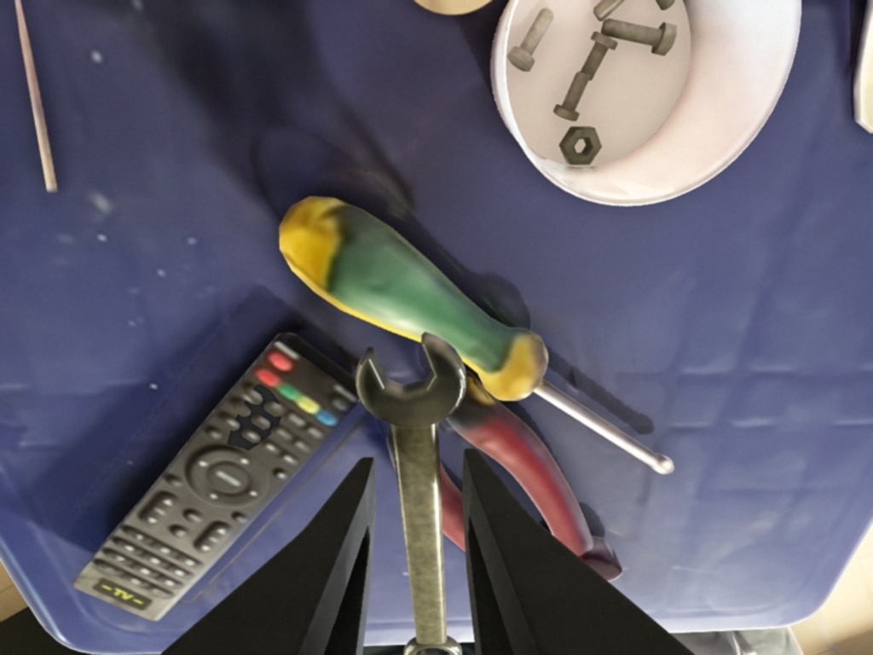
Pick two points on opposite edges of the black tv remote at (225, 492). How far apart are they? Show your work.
True size: about 4.3 cm
Opposite edges: (179, 452), (255, 517)
Size in pixels = sqrt((255 - 179)^2 + (517 - 452)^2) = 100 px
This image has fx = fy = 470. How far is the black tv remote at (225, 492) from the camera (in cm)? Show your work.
Distance = focal length * true size / size in pixels = 470 * 4.3 / 100 = 20.2 cm
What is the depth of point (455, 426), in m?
0.18
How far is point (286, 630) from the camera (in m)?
0.06
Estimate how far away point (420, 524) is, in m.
0.12
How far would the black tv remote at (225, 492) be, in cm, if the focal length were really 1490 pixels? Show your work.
Distance = focal length * true size / size in pixels = 1490 * 4.3 / 100 = 64.1 cm
